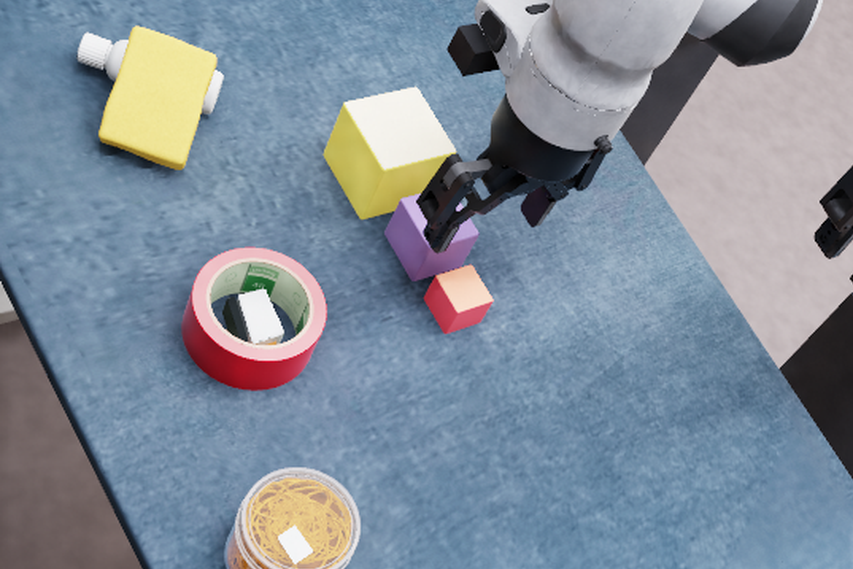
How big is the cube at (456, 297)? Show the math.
Real size ≈ 5.1 cm
Opposite edges: (442, 273), (473, 324)
Apparent size = √((473 − 442)² + (324 − 273)²) = 60 px
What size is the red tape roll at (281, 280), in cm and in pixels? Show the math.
Real size ≈ 10.9 cm
Opposite edges: (231, 386), (276, 252)
Apparent size = √((276 − 231)² + (386 − 252)²) = 141 px
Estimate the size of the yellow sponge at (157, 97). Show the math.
Real size ≈ 9.8 cm
Opposite edges: (138, 155), (177, 40)
Apparent size = √((177 − 138)² + (155 − 40)²) = 121 px
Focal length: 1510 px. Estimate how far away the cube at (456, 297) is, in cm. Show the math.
Distance from the camera = focal length × real size / apparent size = 1510 × 5.1 / 60 = 128.3 cm
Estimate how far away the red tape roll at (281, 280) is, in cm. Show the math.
Distance from the camera = focal length × real size / apparent size = 1510 × 10.9 / 141 = 116.7 cm
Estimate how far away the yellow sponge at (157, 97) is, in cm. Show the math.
Distance from the camera = focal length × real size / apparent size = 1510 × 9.8 / 121 = 122.3 cm
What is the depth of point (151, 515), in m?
1.061
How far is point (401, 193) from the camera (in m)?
1.266
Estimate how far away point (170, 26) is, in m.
1.303
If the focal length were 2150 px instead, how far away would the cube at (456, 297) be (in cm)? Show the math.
Distance from the camera = focal length × real size / apparent size = 2150 × 5.1 / 60 = 182.8 cm
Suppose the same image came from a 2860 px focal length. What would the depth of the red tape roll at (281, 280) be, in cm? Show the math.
Distance from the camera = focal length × real size / apparent size = 2860 × 10.9 / 141 = 221.1 cm
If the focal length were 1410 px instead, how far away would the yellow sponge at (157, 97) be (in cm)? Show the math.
Distance from the camera = focal length × real size / apparent size = 1410 × 9.8 / 121 = 114.2 cm
